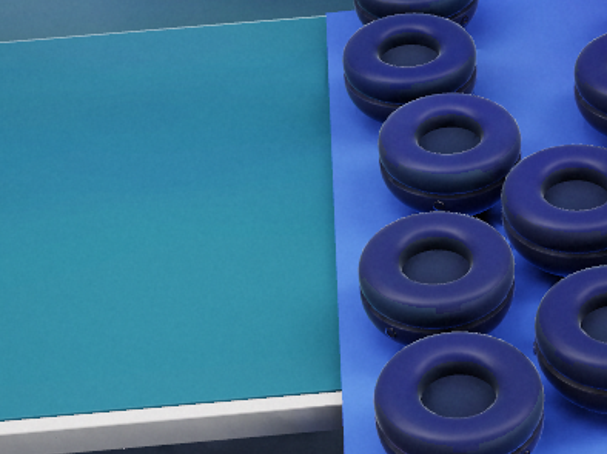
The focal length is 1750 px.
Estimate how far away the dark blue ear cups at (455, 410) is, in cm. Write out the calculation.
Actual size ≈ 7.9 cm
Endpoints: (374, 410), (543, 410)
Size in pixels = 543 − 374 = 169 px
Distance = focal length × actual size ÷ size in pixels = 1750 × 7.9 ÷ 169 = 81.8 cm
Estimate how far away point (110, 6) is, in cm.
121.1
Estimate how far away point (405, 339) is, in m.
0.89
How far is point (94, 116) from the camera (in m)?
1.10
